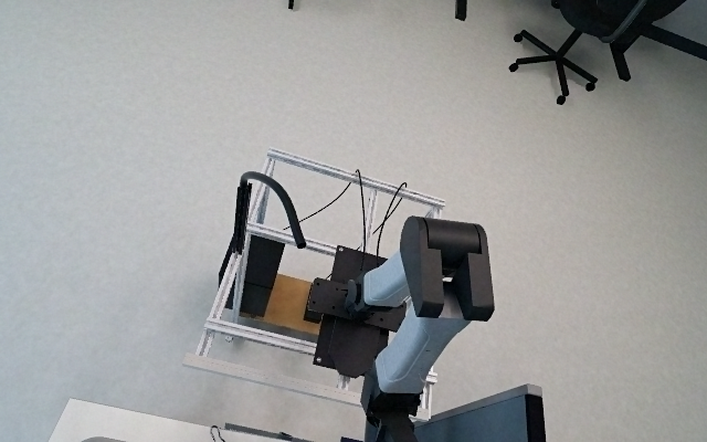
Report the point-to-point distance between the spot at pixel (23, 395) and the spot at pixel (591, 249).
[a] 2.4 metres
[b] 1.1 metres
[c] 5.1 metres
[a]
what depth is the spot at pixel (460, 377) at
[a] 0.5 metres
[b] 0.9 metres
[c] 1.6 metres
[c]
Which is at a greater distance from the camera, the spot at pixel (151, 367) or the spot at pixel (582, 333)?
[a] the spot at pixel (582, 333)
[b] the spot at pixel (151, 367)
[a]
